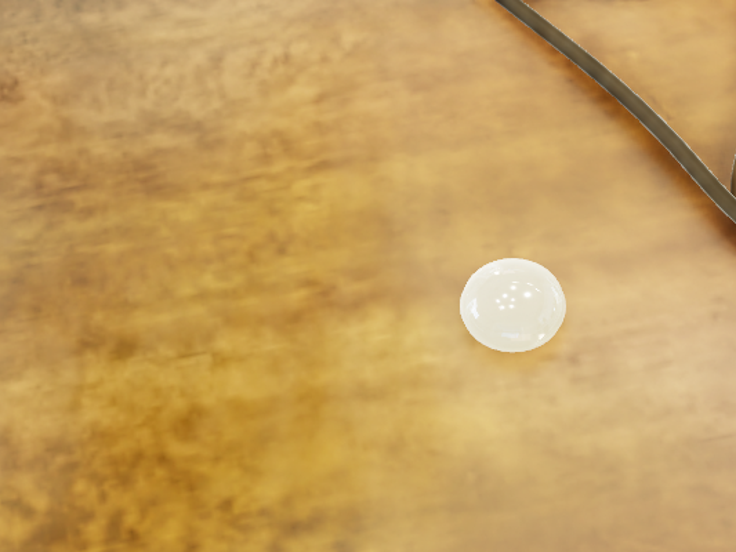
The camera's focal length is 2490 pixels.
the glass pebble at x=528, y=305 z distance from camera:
503 mm
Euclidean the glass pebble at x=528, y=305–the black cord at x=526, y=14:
86 mm
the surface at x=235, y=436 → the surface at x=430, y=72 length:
104 mm
